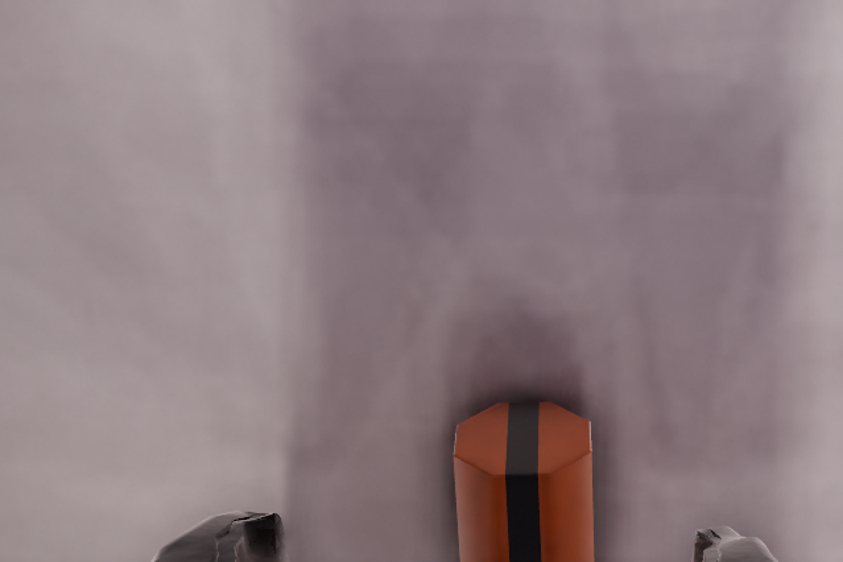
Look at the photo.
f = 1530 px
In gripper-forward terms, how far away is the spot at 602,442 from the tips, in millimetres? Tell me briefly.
13 mm from the fingertips.
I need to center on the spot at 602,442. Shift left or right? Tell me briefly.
Confirmed: right.
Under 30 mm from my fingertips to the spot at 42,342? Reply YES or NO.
NO
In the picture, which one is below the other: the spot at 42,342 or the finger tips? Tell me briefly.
In the picture, the finger tips are below the spot at 42,342.
